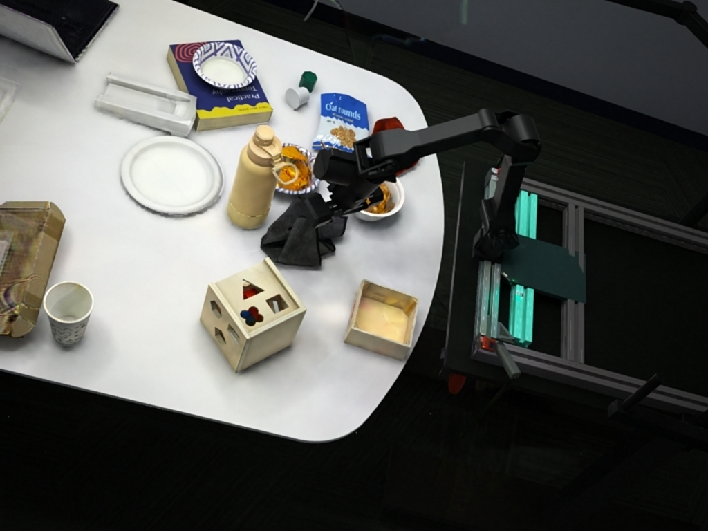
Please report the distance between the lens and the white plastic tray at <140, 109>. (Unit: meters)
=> About 2.04 meters
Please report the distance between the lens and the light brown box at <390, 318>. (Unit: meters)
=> About 1.95 meters
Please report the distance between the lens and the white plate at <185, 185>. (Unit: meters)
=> About 2.01 meters
